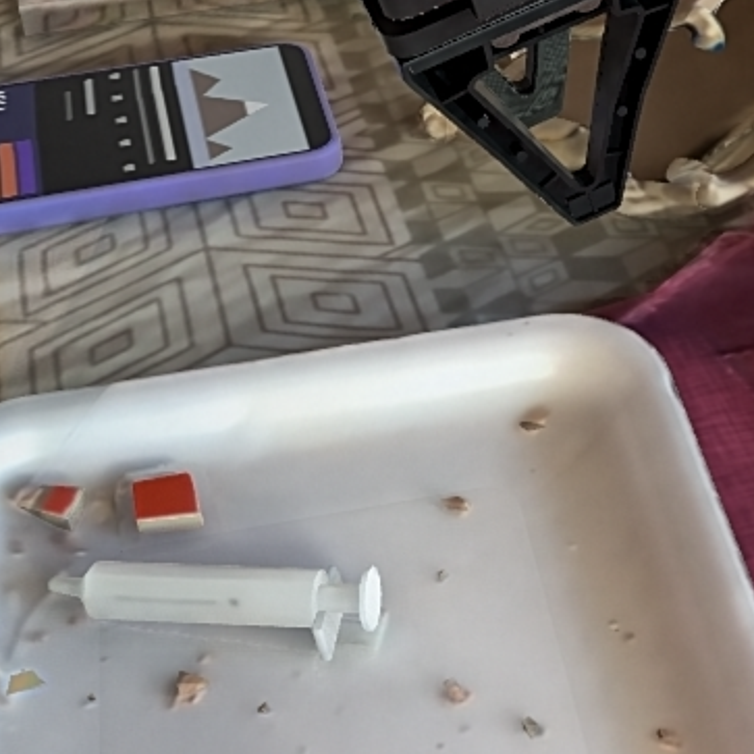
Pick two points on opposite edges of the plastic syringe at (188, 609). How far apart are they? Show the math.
Physical size ~ 7.1 cm
Edges: (85, 608), (379, 613)
Apparent size = sqrt((379 - 85)**2 + (613 - 608)**2) = 294 px
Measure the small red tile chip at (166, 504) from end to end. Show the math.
Physical size ~ 1.5 cm
Edges: (135, 510), (197, 499)
Apparent size = sqrt((197 - 135)**2 + (510 - 499)**2) = 63 px
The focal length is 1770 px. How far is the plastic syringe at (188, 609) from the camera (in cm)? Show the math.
Distance from the camera = focal length * physical size / apparent size = 1770 * 7.1 / 294 = 42.7 cm
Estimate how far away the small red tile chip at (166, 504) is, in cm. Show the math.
Distance from the camera = focal length * physical size / apparent size = 1770 * 1.5 / 63 = 42.1 cm
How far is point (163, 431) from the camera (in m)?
0.464
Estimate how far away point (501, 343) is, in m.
0.483
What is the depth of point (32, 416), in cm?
46.2
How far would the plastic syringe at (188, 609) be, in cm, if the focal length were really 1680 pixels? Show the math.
Distance from the camera = focal length * physical size / apparent size = 1680 * 7.1 / 294 = 40.6 cm
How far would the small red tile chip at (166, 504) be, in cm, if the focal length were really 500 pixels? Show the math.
Distance from the camera = focal length * physical size / apparent size = 500 * 1.5 / 63 = 11.9 cm
